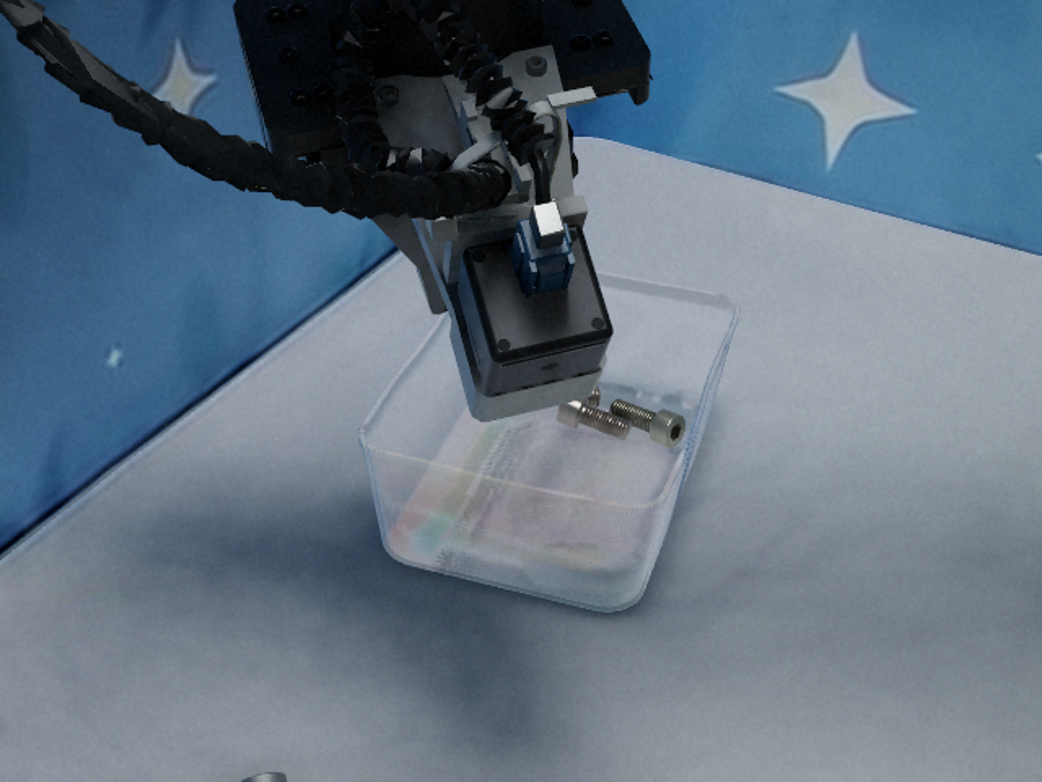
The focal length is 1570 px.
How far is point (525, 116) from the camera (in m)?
0.34
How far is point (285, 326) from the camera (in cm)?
64.9
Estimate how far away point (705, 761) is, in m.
0.46
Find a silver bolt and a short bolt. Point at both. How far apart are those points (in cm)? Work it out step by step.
Silver bolt: at (668, 422), depth ≈ 57.7 cm
Short bolt: at (565, 412), depth ≈ 58.6 cm
Offset across the image ≈ 3.8 cm
Depth offset = 58.6 - 57.7 = 0.9 cm
Distance = √(offset across the image² + depth offset²) = √(3.8² + 0.9²) = 3.9 cm
